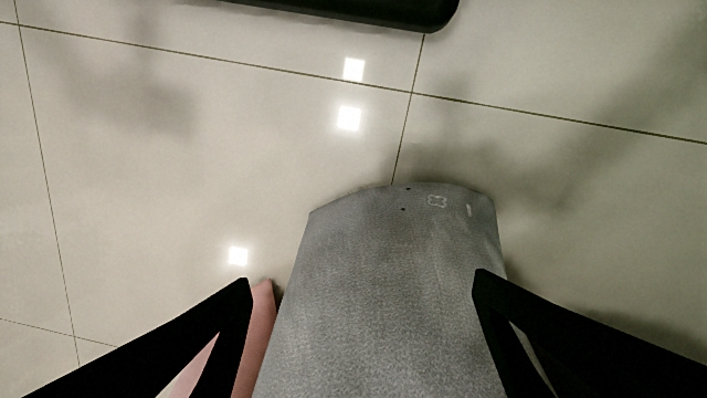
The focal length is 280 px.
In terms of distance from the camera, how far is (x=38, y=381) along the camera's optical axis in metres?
0.673

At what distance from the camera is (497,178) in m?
0.413

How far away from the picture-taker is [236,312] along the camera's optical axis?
3.95 inches

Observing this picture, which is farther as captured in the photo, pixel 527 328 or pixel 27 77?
pixel 27 77

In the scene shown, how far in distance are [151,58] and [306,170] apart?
28.1cm

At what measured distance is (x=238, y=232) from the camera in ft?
1.606

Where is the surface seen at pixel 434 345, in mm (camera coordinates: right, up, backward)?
(56, -100, -193)

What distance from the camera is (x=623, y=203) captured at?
403mm

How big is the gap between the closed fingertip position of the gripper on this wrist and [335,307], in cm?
12.7

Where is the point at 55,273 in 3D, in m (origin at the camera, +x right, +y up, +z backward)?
(-0.597, -0.150, -0.565)

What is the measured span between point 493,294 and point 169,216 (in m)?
0.545

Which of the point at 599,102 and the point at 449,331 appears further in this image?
the point at 599,102

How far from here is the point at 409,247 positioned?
0.267 metres

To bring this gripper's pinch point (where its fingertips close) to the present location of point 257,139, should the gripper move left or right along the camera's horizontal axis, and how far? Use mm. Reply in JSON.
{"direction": "left", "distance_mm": 151}

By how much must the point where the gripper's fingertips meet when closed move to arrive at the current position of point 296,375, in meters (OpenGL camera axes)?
(-0.043, -0.088, -0.083)

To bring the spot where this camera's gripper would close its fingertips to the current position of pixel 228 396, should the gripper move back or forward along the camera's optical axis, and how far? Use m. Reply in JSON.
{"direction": "back", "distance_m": 0.021}

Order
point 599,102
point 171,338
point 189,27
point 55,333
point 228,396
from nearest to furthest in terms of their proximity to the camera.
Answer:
1. point 171,338
2. point 228,396
3. point 599,102
4. point 189,27
5. point 55,333

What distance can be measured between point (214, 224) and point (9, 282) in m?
0.502

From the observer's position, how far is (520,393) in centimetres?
8.5

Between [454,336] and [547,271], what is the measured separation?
33.9 centimetres

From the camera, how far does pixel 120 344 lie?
60.3cm

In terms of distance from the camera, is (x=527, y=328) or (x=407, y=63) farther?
(x=407, y=63)

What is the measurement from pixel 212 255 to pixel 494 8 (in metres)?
0.571

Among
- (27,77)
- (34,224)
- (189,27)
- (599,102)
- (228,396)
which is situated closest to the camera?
(228,396)

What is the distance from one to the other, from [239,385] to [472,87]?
48.4cm

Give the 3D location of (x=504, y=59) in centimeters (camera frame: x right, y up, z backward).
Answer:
(19.6, 18.2, -36.7)

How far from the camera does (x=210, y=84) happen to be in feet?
1.379
